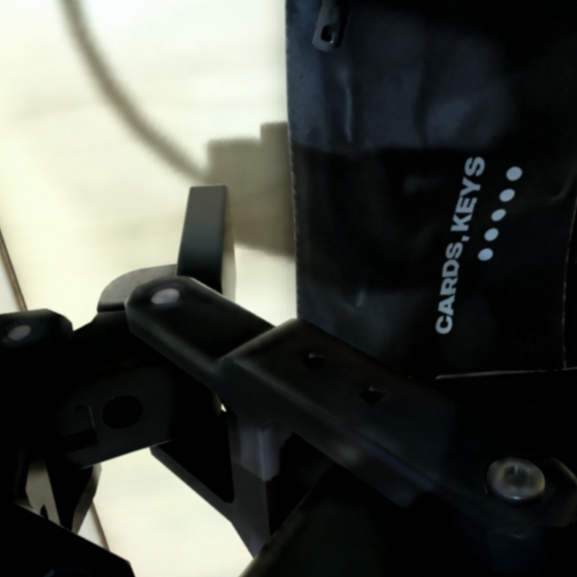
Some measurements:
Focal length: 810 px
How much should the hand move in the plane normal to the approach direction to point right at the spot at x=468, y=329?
1.4 cm right / 4.8 cm down
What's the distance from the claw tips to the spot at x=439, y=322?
4.9 cm
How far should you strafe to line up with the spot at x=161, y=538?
7.6 cm left
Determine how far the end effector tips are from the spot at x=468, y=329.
5.4 cm
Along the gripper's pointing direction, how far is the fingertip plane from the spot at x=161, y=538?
3.5 cm
